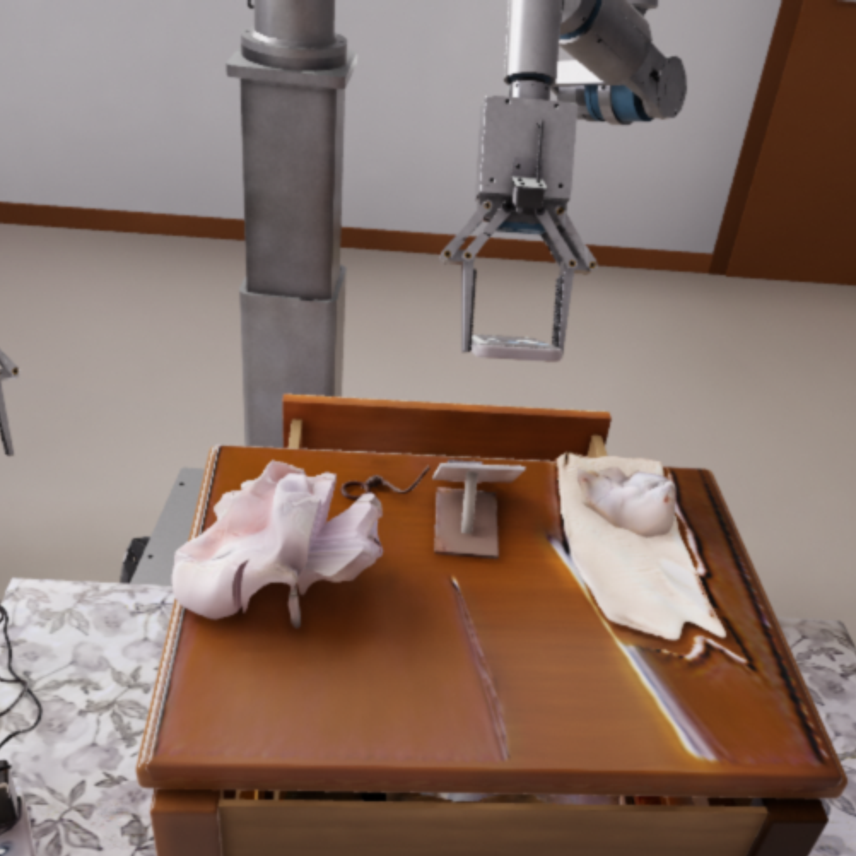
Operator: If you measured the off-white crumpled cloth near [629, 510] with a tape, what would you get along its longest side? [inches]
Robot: 3.5
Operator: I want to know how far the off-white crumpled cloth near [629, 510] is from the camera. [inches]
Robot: 35.5
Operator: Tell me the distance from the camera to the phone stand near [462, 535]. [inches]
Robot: 34.6
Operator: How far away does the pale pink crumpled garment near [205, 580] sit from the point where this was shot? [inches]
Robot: 29.6
